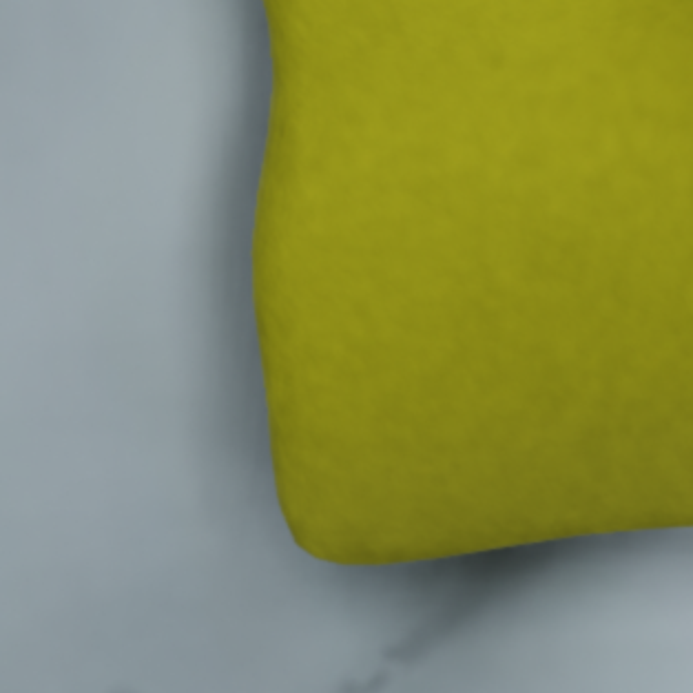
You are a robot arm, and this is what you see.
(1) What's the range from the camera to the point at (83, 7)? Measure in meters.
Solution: Looks like 0.162 metres.
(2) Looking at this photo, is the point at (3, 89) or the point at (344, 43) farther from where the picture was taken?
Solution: The point at (3, 89) is more distant.
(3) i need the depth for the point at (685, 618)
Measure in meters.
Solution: Close to 0.181 metres.
